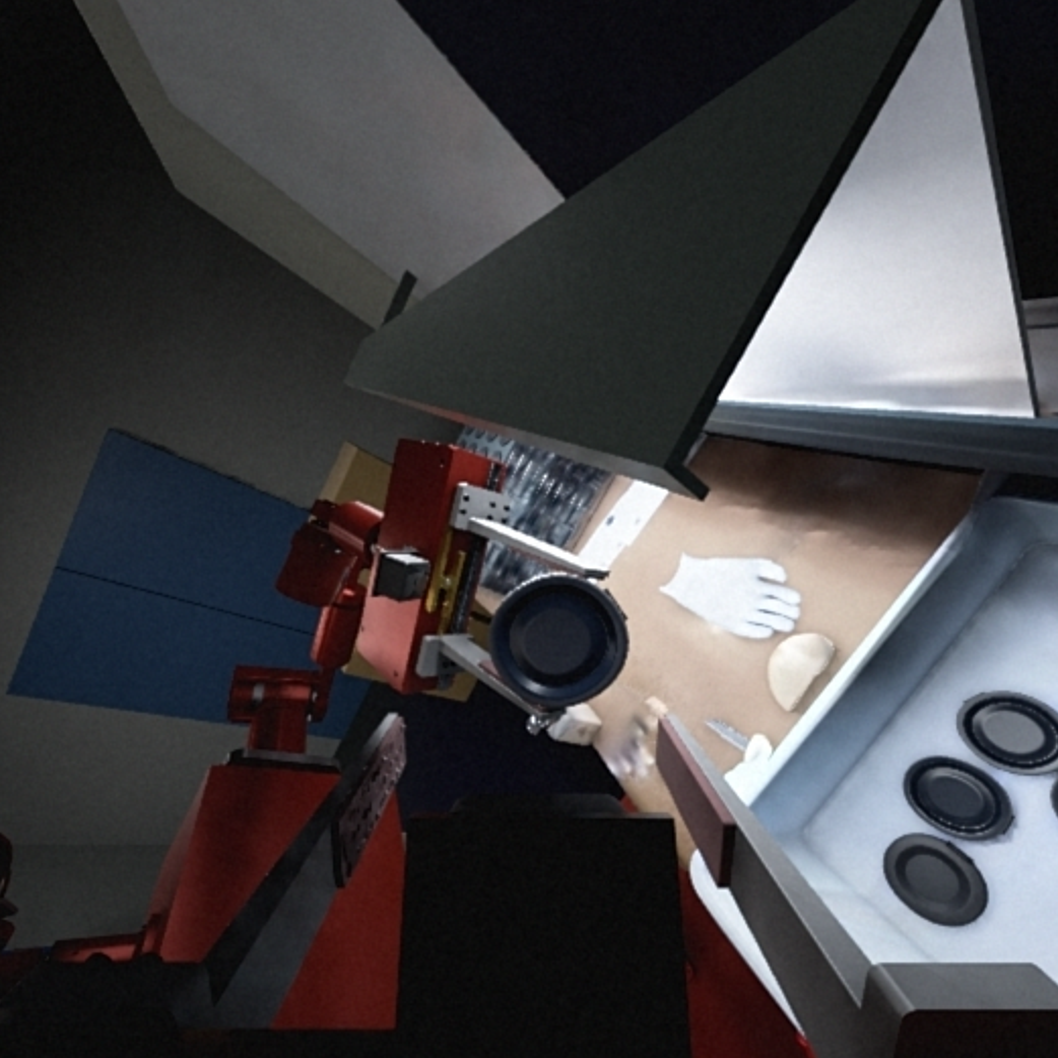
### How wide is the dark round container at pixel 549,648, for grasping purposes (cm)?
approx. 6.8 centimetres

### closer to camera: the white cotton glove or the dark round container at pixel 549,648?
the dark round container

